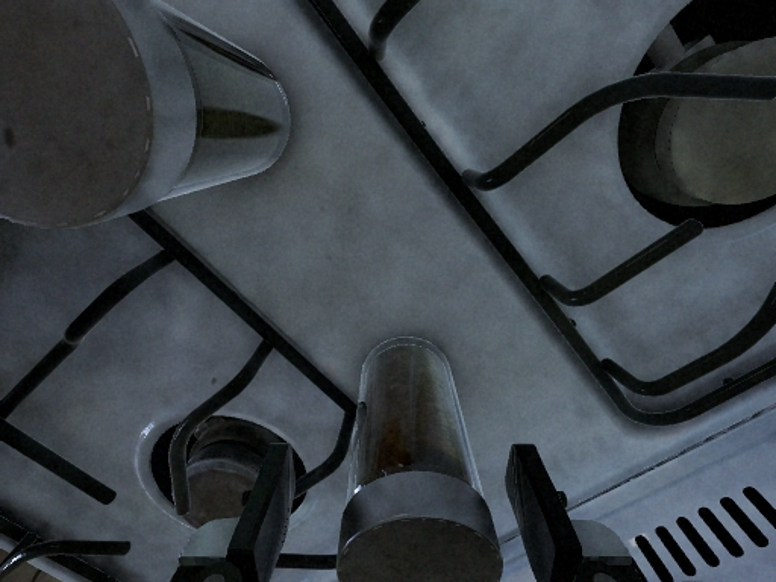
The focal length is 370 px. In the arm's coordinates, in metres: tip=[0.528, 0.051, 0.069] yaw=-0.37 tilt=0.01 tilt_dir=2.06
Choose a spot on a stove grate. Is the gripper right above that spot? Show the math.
Stove grate: at (597, 100)
Going straight down, the gripper lands at: (397, 373)
Gap right in the picture: about 0.058 m
Gap up in the picture: about 0.115 m
Picture right, in the arm's axes = (cos(yaw), sin(yaw)) = (cos(-0.37), sin(-0.37)) = (0.932, -0.362)
Picture up, in the arm's axes = (-sin(yaw), cos(yaw)) = (0.362, 0.932)
Move = gap right * picture right + gap up * picture up = 0.058 * (0.932, -0.362) + 0.115 * (0.362, 0.932) = (0.096, 0.086) m
Goal = tip + move = (0.528, 0.051) + (0.096, 0.086) = (0.624, 0.137) m
Distance to move = sqrt(0.096^2 + 0.086^2) = 0.129 m
Lined up (within 0.02 m)? 0.129 >= 0.02, so no
